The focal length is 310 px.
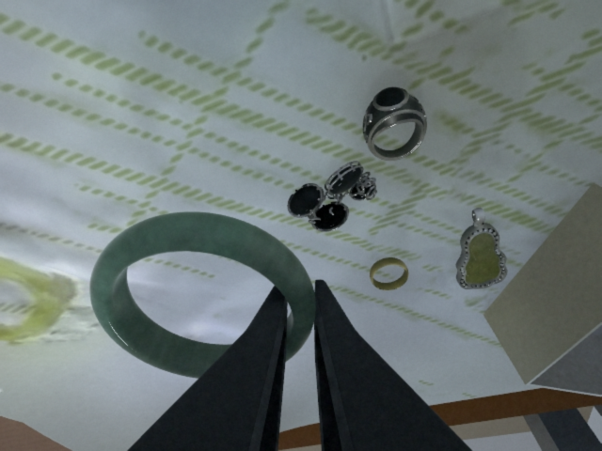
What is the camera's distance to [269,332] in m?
0.074

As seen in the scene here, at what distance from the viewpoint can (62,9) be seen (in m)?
0.108

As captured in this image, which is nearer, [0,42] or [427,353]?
[0,42]

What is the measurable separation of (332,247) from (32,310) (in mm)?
182

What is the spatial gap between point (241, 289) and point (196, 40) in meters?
0.131

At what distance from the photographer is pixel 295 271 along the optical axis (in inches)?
3.61

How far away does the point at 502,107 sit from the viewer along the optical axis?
0.428 feet

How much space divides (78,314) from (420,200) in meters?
0.211

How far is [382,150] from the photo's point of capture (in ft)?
0.456

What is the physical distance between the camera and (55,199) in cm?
14.7

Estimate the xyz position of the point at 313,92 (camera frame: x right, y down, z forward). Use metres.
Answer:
(0.005, -0.055, 0.127)

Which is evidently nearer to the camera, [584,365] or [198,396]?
[198,396]

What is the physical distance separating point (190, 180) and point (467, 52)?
0.418 feet

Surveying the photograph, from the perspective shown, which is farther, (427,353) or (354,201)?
(427,353)

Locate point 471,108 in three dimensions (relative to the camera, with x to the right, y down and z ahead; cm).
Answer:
(7.2, -4.9, 13.1)

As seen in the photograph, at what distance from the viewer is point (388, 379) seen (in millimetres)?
58

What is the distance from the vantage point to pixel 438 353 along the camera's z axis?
0.739ft
